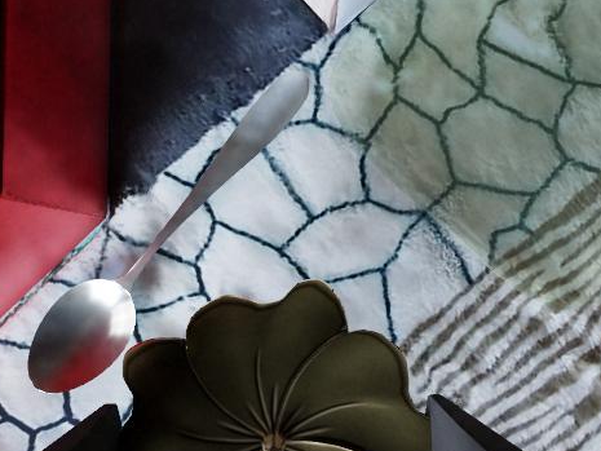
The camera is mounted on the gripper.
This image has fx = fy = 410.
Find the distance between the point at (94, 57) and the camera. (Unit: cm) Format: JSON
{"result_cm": 12.1}
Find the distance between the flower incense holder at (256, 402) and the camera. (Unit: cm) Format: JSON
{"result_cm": 10.4}
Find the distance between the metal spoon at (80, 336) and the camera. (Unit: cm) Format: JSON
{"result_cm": 12.6}
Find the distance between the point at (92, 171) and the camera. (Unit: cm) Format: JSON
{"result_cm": 11.9}
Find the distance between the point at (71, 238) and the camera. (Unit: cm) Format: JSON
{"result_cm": 12.1}
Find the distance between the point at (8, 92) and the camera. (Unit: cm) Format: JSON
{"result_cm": 8.0}
